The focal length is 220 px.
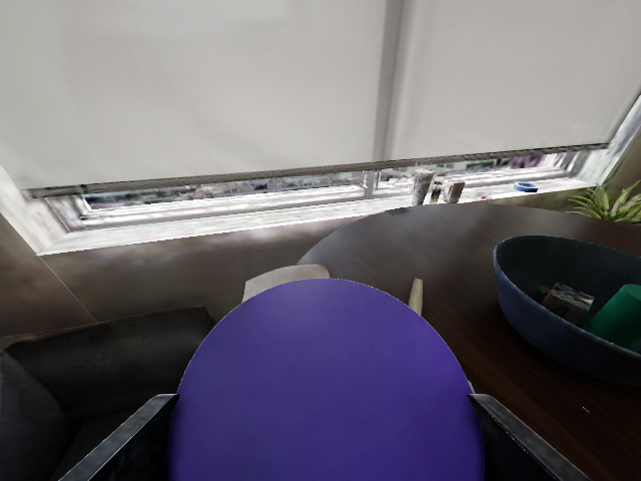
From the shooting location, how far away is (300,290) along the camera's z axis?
106mm

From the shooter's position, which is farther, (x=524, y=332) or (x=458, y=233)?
(x=458, y=233)

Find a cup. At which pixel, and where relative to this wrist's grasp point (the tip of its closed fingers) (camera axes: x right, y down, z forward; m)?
(419,184), offset (0.409, -0.286, 0.833)

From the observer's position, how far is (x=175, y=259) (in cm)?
82.9

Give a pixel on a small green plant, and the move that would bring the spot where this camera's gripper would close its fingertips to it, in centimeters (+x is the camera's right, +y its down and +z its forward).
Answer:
(615, 212), offset (134.7, -18.1, 92.4)

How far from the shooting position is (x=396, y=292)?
0.957ft

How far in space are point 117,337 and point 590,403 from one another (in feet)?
3.31

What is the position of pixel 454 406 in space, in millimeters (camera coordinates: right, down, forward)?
(37, 46, 61)

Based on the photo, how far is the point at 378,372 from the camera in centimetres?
7.0

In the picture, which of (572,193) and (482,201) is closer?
(482,201)

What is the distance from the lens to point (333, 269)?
0.34 meters

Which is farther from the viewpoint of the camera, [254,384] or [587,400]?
[587,400]

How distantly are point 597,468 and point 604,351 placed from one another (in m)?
0.08

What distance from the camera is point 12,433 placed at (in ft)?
1.90

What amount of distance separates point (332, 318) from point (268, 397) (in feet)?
0.12

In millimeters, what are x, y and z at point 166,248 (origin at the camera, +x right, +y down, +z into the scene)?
(-560, 27, 798)

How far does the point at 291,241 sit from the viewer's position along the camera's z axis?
0.90 metres

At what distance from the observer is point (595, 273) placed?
10.11 inches

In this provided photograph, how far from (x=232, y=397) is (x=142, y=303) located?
43.72 inches
